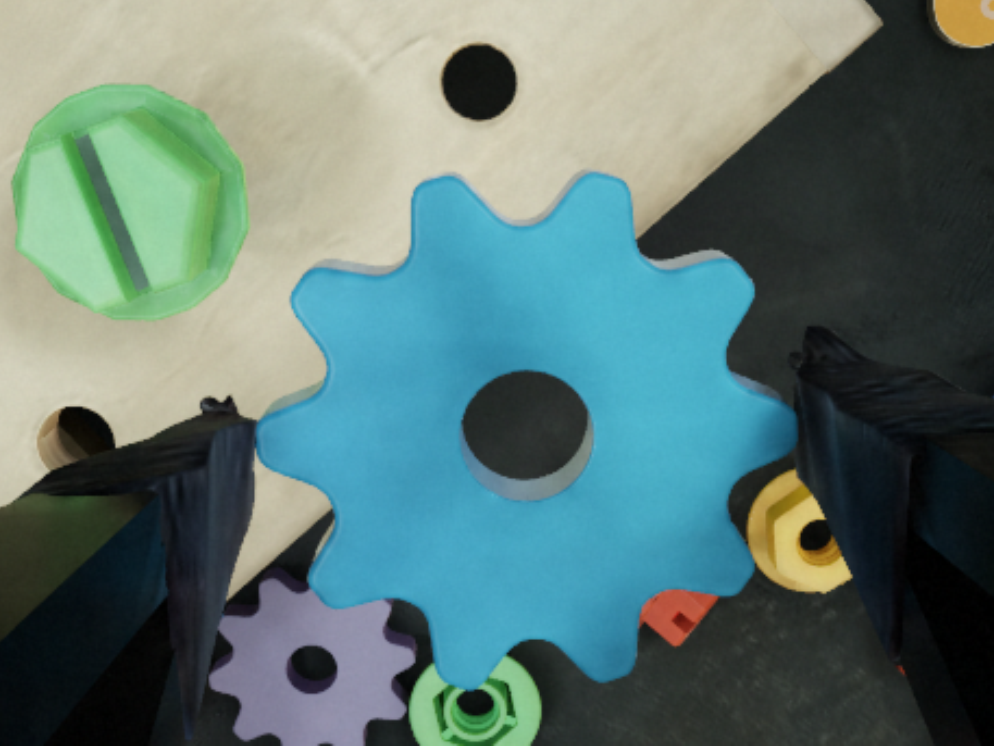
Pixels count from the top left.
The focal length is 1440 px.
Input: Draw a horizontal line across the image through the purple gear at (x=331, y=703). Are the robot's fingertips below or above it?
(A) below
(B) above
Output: (B)
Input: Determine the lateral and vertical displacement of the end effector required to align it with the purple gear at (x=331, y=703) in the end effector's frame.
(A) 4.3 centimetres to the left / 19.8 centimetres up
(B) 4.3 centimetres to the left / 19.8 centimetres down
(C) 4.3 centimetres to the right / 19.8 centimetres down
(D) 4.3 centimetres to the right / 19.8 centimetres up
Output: (B)
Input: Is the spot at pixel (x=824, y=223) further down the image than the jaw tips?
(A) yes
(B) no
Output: (B)
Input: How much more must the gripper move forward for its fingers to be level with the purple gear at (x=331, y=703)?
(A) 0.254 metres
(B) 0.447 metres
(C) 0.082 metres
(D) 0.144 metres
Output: (D)
